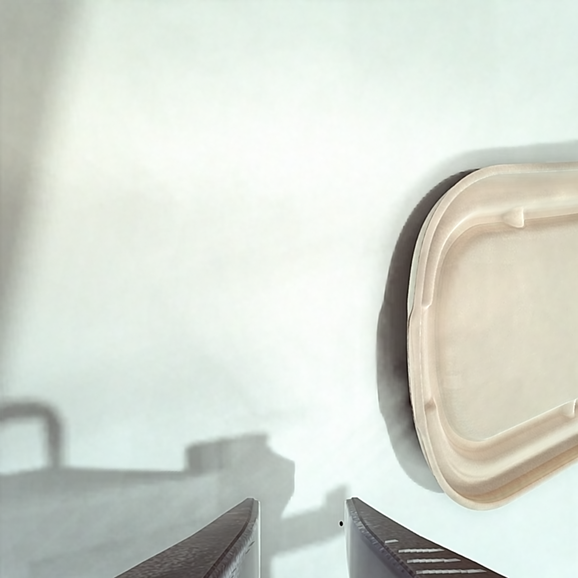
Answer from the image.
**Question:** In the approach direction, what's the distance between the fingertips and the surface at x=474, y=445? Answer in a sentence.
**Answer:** The gripper's remaining advance to be level with the surface at x=474, y=445 is 6.2 cm.

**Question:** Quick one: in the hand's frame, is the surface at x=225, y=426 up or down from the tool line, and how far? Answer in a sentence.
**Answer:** The up/down offset of the surface at x=225, y=426 from the tool axis, in the gripper frame, is 1.7 cm up.

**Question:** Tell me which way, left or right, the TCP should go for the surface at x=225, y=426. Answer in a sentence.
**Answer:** The surface at x=225, y=426 is positioned to the gripper's left.

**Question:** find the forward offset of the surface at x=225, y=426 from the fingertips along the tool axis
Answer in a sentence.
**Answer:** The along-axis distance from the fingertips to the surface at x=225, y=426 works out to 1.9 cm.

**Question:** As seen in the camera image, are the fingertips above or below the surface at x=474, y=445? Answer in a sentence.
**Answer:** The fingertips appear below the surface at x=474, y=445 in the camera image.

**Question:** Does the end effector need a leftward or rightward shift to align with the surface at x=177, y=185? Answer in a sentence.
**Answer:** To center on the surface at x=177, y=185, the arm must translate left.

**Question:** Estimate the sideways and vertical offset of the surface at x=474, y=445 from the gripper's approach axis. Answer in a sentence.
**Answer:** The in-plane displacement from the gripper axis to the surface at x=474, y=445 amounts to 6.7 cm right and 1.1 cm down.

